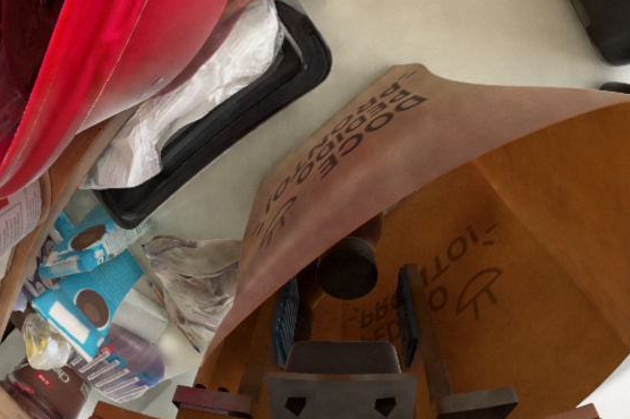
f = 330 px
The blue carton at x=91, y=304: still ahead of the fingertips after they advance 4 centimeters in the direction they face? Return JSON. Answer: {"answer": true}
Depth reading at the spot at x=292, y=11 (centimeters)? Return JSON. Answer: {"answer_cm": 19.0}
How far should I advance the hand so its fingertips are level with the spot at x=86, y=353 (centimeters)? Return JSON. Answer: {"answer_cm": 3.0}
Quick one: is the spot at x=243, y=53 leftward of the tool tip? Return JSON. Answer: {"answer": true}
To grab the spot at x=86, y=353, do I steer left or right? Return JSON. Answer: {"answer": "left"}
